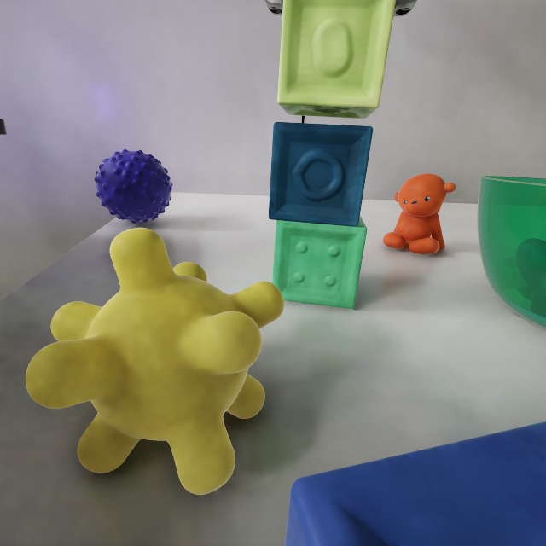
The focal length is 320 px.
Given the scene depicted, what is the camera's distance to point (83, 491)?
0.090 meters

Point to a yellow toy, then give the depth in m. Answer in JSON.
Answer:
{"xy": [155, 385], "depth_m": 0.078}

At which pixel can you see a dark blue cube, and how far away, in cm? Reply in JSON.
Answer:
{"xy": [315, 181], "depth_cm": 18.5}

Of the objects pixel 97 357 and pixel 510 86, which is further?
pixel 510 86

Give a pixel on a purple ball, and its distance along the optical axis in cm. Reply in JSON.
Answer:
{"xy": [125, 186], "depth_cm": 35.0}

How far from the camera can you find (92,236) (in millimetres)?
330

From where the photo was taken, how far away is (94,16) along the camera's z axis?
55.8cm

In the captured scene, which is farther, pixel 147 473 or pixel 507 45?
pixel 507 45

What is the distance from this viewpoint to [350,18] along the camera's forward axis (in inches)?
6.25

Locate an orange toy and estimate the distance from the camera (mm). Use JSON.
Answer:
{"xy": [420, 192], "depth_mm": 332}

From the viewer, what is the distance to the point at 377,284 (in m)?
0.252

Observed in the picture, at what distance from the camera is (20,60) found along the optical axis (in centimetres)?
56.4

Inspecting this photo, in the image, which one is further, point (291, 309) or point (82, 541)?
point (291, 309)

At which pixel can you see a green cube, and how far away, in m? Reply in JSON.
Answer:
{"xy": [305, 270], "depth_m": 0.205}

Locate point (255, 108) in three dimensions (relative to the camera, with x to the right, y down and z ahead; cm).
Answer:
(-3.5, -33.3, 65.3)

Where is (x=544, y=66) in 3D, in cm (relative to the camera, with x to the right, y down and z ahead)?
(60.6, -45.9, 71.8)

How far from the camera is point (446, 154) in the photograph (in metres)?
0.756

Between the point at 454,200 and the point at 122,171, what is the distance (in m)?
0.768

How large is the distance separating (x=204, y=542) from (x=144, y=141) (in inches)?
27.32

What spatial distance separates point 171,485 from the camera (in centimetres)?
9.3

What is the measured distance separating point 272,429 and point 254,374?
3.1cm
